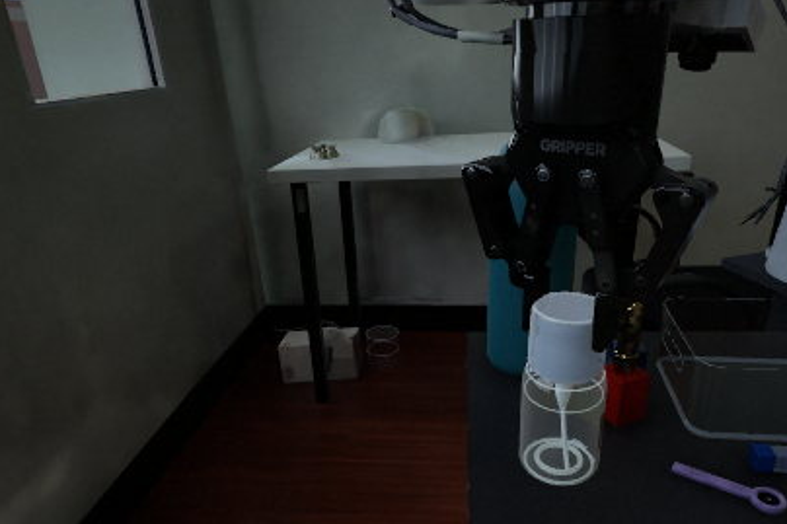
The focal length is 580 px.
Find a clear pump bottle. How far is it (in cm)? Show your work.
Location: (569, 369)
Edges: (557, 484), (571, 292)
Span in pixels = sqrt((571 - 557)^2 + (484 - 292)^2) = 193 px
Physical span ≈ 12.2 cm
Depth = focal length * physical span / span in pixels = 580 * 12.2 / 193 = 36.7 cm
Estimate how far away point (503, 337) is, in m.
0.524
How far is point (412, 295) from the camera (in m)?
2.219
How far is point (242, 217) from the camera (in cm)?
207.0
